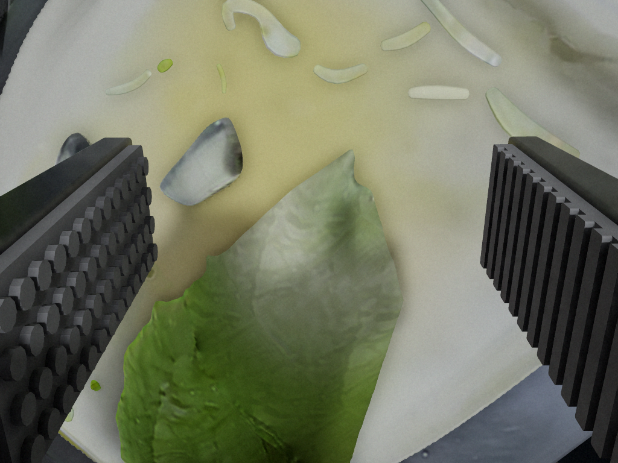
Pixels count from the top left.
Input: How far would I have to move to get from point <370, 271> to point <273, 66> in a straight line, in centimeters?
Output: Around 10.3 centimeters, point to point.
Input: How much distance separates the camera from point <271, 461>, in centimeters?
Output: Maybe 29.0 centimeters.
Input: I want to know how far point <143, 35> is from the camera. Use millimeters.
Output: 279 millimeters from the camera.
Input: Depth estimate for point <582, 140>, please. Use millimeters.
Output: 258 millimeters from the camera.
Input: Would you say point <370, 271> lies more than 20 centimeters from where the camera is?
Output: Yes.
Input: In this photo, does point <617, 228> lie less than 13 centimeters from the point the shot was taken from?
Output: Yes.
